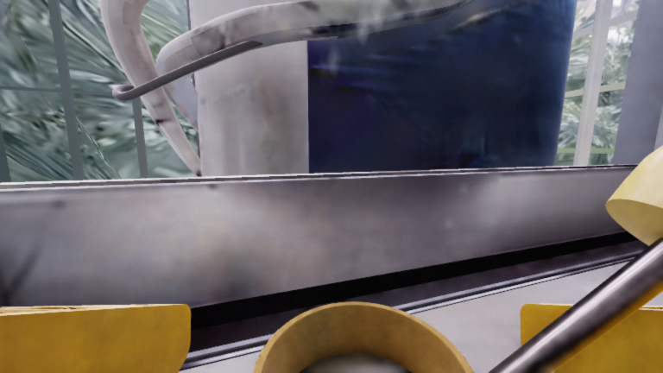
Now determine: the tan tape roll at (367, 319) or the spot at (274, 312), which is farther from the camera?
The spot at (274, 312)
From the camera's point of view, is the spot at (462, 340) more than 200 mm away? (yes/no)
No
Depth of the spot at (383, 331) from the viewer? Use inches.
Around 4.3 in
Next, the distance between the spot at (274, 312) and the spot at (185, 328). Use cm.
Around 10.2 cm
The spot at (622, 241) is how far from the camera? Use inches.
Around 11.3 in
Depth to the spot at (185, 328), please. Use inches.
Around 2.8 in
